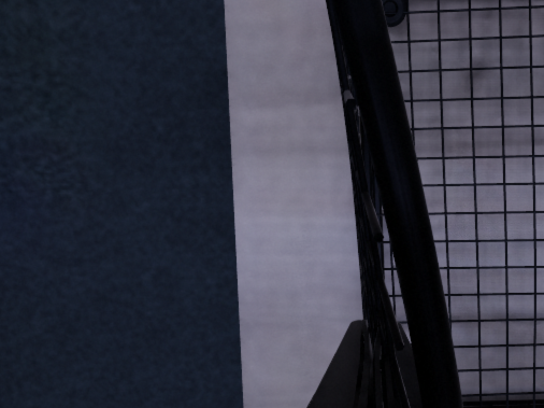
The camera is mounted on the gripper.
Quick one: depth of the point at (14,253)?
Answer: Its depth is about 39.8 inches.
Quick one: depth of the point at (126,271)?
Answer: Its depth is about 38.4 inches.
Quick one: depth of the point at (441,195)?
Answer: Its depth is about 7.8 inches.
